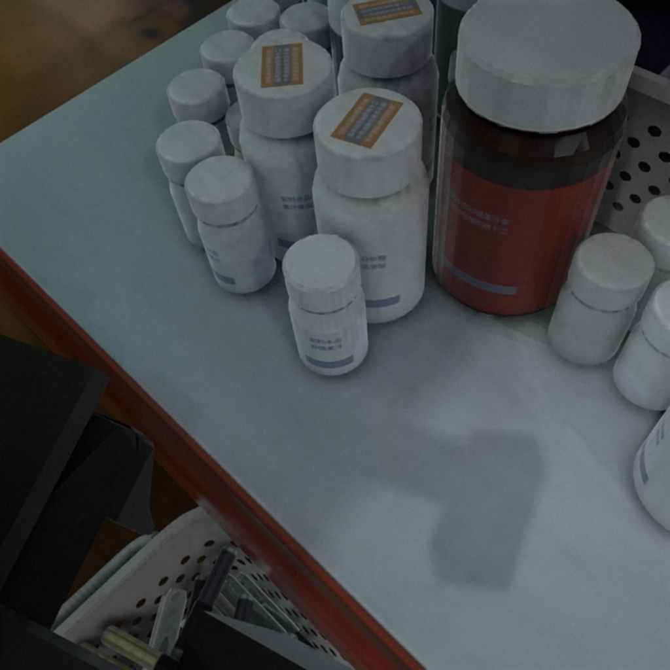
in the picture how much farther away the yellow-beige rod near (x=114, y=640) is than point (x=577, y=185)
A rough figure will do. 8 centimeters
So how far away from us is the small white bottle near (x=233, y=261) in this picture? A rough figure will do. 30 centimeters
Which of point (x=294, y=69) and point (x=95, y=608) is at the front, depth-wise? Point (x=294, y=69)
